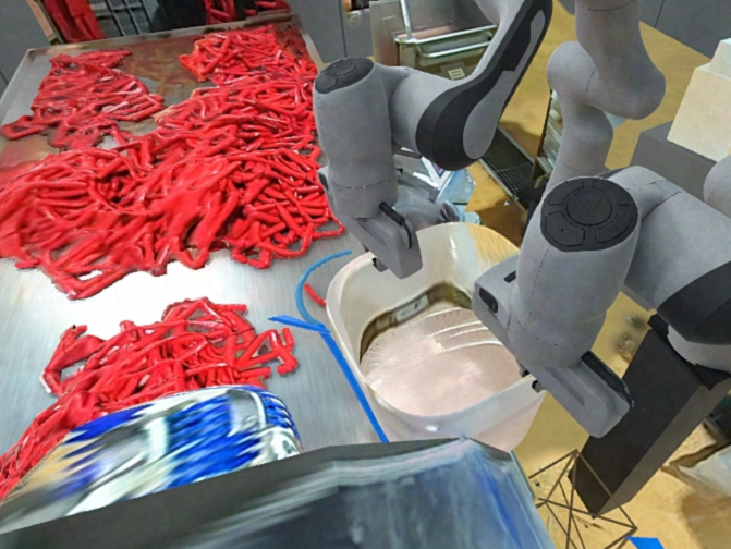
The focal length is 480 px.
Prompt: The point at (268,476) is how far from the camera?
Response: ~10.5 inches

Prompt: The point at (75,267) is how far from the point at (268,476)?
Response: ~44.6 inches

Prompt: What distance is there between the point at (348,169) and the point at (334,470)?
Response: ~15.3 inches

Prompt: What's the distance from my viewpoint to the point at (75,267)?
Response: ~47.4 inches

